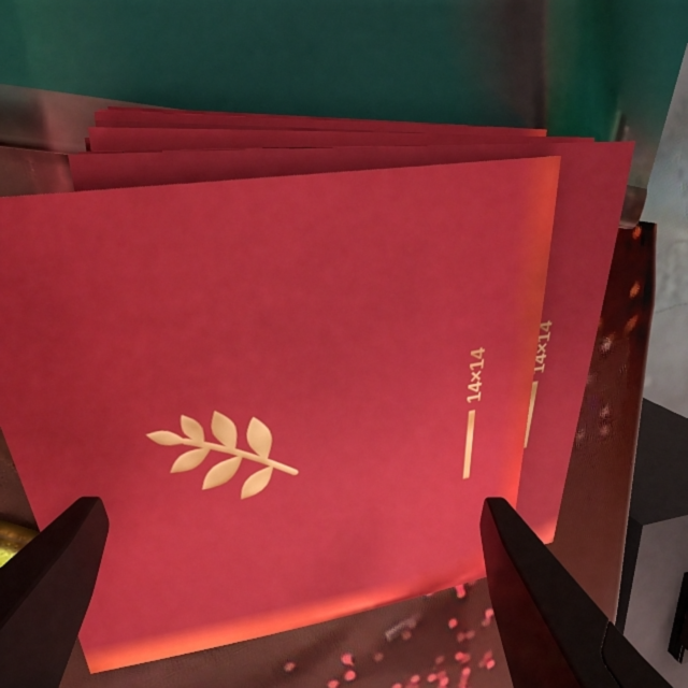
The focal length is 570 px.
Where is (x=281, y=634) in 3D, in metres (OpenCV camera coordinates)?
(-0.028, 0.129, 0.251)

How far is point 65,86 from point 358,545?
15.8 centimetres

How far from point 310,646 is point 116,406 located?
7.01 inches

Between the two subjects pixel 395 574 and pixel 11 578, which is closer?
pixel 11 578

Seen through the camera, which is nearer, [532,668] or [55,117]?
[532,668]

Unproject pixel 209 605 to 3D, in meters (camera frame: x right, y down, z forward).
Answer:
(-0.040, 0.078, 0.169)

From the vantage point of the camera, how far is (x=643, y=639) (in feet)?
1.116

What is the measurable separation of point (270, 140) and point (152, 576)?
12.4cm

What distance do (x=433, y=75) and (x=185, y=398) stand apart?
13.3cm

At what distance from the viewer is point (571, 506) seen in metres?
0.286

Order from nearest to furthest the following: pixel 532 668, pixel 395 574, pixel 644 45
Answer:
1. pixel 532 668
2. pixel 395 574
3. pixel 644 45

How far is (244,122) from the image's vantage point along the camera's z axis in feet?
0.525

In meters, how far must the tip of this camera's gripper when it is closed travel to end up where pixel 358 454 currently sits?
0.036

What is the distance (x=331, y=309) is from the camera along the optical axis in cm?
13.9

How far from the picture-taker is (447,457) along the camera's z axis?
0.560 feet

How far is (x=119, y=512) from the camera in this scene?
0.149 m

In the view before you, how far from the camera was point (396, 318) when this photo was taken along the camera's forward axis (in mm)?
146

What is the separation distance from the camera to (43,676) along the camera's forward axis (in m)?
0.105

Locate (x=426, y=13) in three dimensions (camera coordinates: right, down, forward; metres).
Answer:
(0.026, -0.106, 0.182)

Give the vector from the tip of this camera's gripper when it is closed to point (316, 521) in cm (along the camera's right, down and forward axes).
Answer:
(0.3, 1.4, 3.8)

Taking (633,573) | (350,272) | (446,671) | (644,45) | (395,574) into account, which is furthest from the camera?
(633,573)

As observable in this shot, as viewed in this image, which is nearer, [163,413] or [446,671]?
[163,413]

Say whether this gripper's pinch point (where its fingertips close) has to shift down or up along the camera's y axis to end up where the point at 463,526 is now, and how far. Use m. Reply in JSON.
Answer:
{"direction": "down", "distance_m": 0.022}

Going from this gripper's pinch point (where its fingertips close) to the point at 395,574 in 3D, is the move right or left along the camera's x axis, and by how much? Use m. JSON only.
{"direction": "right", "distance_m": 0.028}

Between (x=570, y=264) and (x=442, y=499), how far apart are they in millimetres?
80

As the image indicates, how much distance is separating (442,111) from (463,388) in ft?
0.319

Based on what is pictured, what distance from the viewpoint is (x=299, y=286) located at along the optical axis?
0.134 metres
